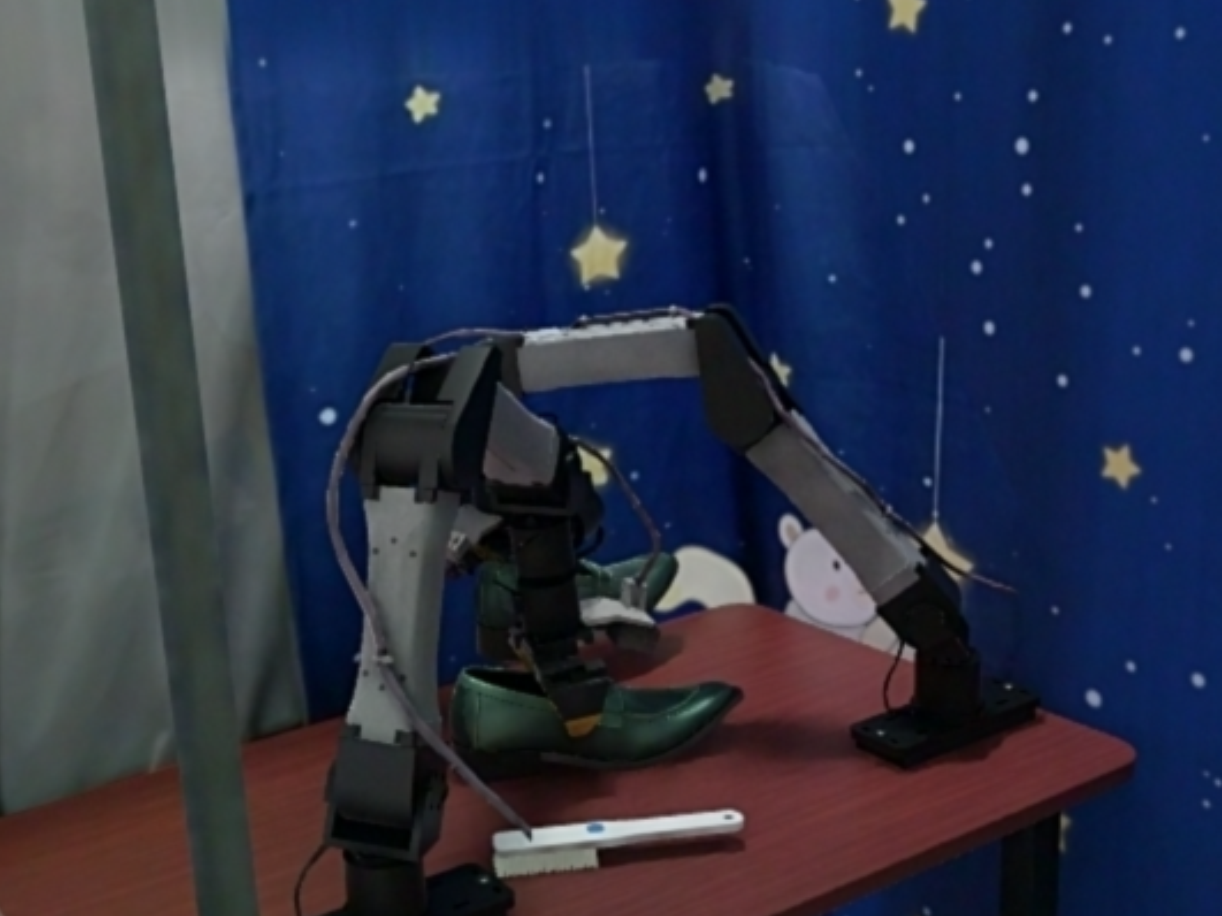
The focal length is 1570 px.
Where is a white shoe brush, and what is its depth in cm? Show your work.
Pixel: (546, 852)
Endpoints: (494, 855), (738, 829)
Apparent size = sqrt((738 - 494)**2 + (855 - 829)**2) = 245 px
True size ~ 20.9 cm
Distance from the camera = focal length * true size / apparent size = 1570 * 20.9 / 245 = 133.9 cm
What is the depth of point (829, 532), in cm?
148.8
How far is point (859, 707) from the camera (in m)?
1.601
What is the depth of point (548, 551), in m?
1.450
